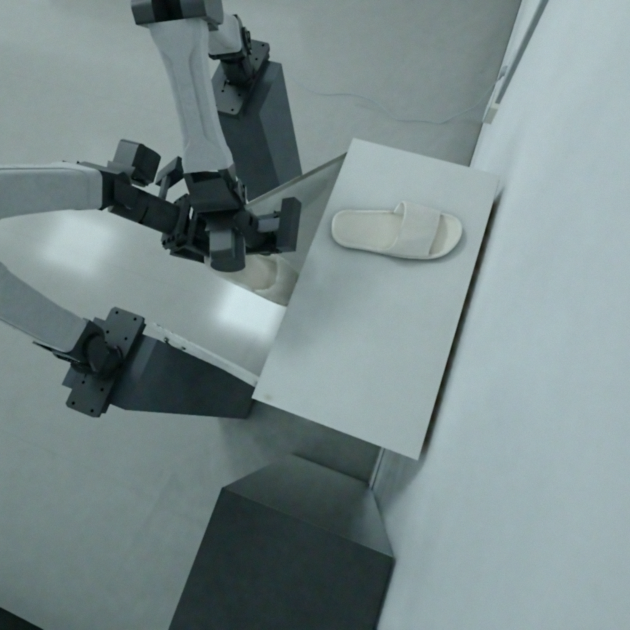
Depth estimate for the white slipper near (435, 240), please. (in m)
0.82
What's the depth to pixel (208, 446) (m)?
1.63
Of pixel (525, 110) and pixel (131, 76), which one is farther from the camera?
pixel (131, 76)
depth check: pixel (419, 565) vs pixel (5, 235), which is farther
pixel (5, 235)
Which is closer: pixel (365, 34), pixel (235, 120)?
pixel (235, 120)
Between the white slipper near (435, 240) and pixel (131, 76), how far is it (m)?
2.07
